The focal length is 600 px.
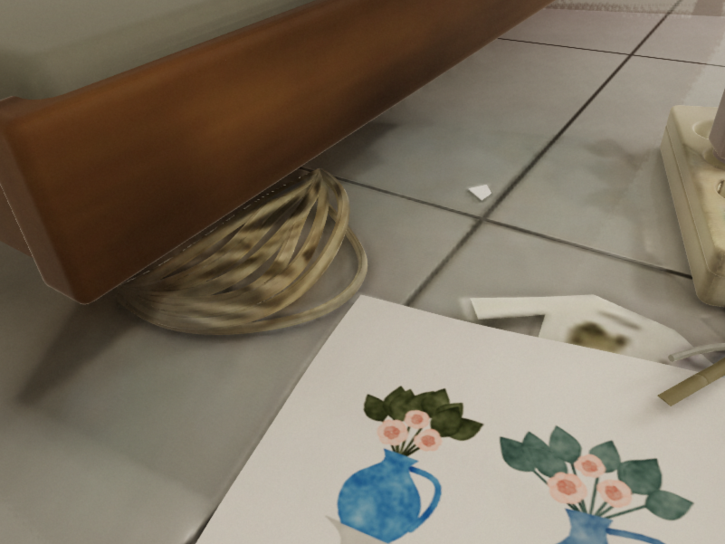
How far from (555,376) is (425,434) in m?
0.075

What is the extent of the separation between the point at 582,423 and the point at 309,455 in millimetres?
128

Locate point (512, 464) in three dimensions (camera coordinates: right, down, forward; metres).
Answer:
(0.066, 0.085, 0.266)

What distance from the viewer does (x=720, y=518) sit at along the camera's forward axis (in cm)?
24.3

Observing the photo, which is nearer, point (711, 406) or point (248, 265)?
point (711, 406)

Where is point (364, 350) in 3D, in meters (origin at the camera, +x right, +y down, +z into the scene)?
(0.001, 0.043, 0.326)

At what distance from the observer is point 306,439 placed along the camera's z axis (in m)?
0.282

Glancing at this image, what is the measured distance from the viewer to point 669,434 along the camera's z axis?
27.6cm

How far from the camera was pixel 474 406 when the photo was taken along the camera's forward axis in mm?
292

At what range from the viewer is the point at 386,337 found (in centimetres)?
33.3

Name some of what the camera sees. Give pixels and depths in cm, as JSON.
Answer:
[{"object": "coiled beige cord", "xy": [187, 291], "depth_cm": 35.7}]

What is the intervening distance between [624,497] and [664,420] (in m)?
0.050

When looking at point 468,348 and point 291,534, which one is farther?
point 468,348

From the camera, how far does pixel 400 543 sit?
9.43 inches

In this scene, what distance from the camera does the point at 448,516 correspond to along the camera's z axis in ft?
0.814

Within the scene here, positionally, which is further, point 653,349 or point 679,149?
point 679,149

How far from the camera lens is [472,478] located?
0.858 ft

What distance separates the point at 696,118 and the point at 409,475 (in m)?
0.377
